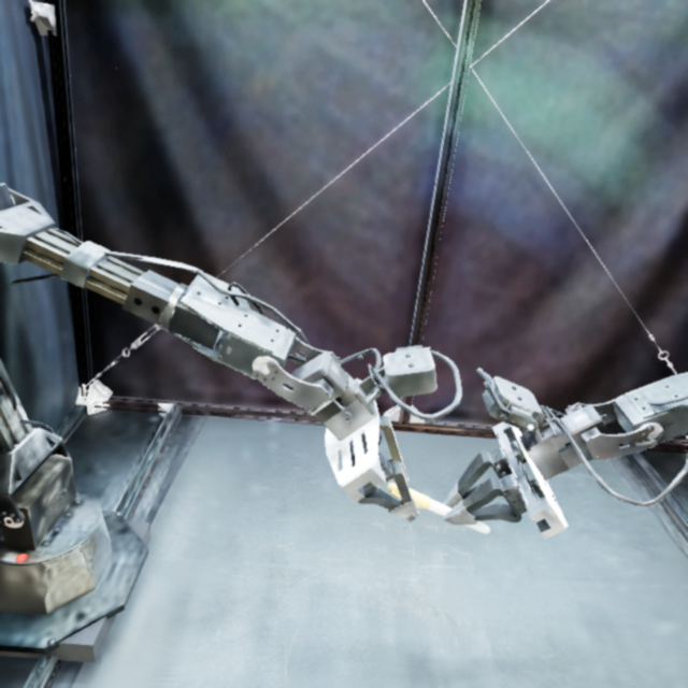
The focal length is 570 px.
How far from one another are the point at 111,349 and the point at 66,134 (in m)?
0.379

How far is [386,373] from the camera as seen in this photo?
0.529 metres

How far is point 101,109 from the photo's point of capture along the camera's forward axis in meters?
0.874

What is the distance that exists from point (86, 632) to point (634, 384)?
0.980m

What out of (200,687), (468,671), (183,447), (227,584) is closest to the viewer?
(200,687)

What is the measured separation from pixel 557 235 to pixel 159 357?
0.741m

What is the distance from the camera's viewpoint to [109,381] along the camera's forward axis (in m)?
1.076

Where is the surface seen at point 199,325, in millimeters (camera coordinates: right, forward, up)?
(-131, 513, 17)

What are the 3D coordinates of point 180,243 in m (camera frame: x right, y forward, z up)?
(-0.279, 0.963, 0.171)

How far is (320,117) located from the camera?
0.878m

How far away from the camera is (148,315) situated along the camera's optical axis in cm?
50.7

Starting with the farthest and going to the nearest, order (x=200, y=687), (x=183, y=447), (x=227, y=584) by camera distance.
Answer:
(x=183, y=447), (x=227, y=584), (x=200, y=687)

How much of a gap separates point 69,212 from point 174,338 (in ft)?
0.892

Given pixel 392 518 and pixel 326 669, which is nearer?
pixel 326 669

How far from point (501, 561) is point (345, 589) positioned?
23.4cm

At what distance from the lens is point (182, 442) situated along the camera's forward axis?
1002 millimetres

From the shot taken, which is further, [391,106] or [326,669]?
[391,106]

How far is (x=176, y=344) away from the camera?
104.3cm

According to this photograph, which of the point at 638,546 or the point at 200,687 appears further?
the point at 638,546

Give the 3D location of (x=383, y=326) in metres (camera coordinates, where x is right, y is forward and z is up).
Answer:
(0.071, 1.026, 0.032)

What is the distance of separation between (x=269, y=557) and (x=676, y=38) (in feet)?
3.123

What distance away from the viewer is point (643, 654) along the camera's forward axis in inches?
27.27

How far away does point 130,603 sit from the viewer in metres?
0.693
